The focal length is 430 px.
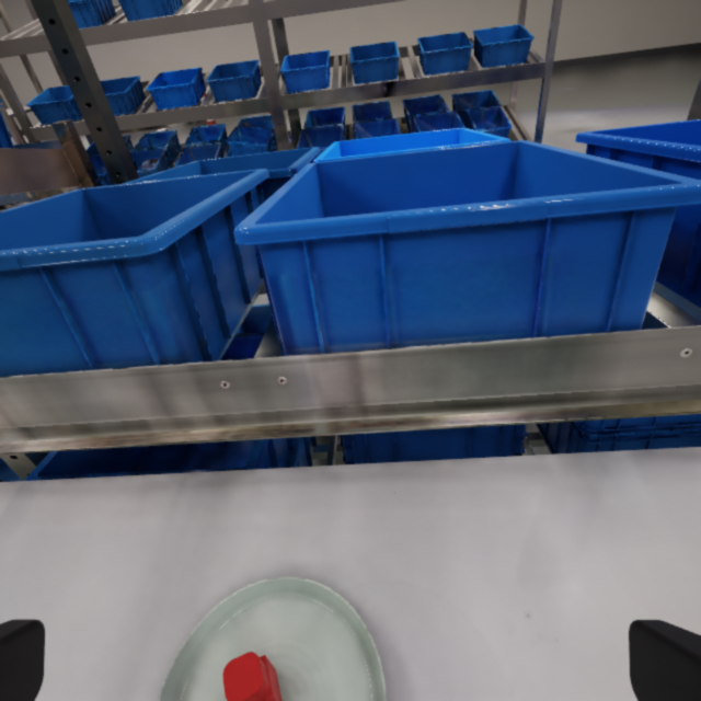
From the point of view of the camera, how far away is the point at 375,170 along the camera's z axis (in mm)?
751

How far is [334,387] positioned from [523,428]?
632 millimetres

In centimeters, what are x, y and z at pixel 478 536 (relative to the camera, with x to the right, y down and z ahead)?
(12.8, 18.7, 43.4)

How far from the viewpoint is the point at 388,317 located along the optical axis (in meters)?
0.401

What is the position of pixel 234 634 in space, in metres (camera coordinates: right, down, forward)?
(-0.103, 0.253, 0.385)

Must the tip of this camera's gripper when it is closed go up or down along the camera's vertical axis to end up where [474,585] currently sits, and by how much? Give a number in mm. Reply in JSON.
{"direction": "down", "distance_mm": 172}

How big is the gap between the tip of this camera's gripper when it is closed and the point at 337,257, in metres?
0.335

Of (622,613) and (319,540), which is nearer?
(622,613)

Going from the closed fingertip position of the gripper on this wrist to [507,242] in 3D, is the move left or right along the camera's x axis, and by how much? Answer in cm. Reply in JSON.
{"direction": "right", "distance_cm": 13.3}

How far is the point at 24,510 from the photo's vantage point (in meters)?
0.521

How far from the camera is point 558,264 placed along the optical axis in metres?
0.369

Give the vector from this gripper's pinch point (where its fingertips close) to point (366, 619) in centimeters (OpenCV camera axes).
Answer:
(1.6, 19.6, 32.4)

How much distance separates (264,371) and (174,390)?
99 millimetres

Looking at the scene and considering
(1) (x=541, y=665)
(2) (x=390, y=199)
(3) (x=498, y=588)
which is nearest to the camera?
(1) (x=541, y=665)

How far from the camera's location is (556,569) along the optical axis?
0.402m

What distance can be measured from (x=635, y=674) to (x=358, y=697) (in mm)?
361

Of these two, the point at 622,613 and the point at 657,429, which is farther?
the point at 657,429

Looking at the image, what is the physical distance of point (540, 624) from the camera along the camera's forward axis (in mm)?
369

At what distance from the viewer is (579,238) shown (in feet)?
1.170

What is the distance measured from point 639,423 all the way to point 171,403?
82.1 cm

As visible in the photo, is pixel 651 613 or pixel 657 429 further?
pixel 657 429

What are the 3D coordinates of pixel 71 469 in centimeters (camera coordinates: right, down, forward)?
(-46.6, 19.9, 72.3)

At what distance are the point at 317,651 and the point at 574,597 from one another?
9.07 inches

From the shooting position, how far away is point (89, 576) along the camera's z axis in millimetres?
448

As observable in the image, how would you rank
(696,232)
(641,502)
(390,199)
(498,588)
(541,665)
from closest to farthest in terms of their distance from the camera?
(541,665)
(498,588)
(641,502)
(696,232)
(390,199)

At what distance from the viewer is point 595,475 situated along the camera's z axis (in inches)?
18.54

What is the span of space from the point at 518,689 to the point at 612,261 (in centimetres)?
35.3
